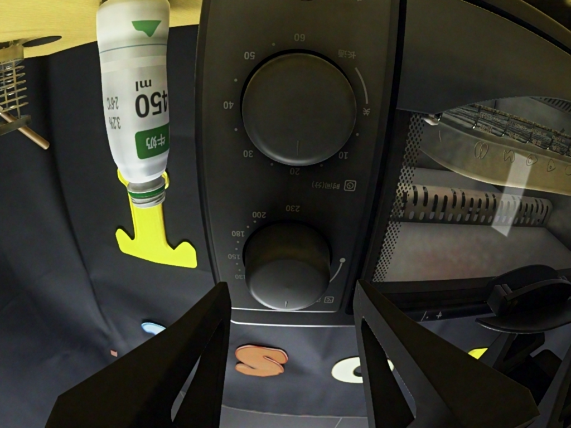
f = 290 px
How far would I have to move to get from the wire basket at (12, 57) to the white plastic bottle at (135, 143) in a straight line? About 20.8 centimeters.
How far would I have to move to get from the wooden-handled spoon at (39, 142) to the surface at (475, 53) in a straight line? About 46.3 centimeters.
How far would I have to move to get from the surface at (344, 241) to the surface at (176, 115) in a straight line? About 57.7 centimeters.
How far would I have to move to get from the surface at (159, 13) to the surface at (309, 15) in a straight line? About 17.4 centimeters.
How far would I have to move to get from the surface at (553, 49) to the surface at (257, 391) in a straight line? About 142.5 centimeters.
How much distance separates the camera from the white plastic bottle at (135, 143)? About 21.3 centimeters.
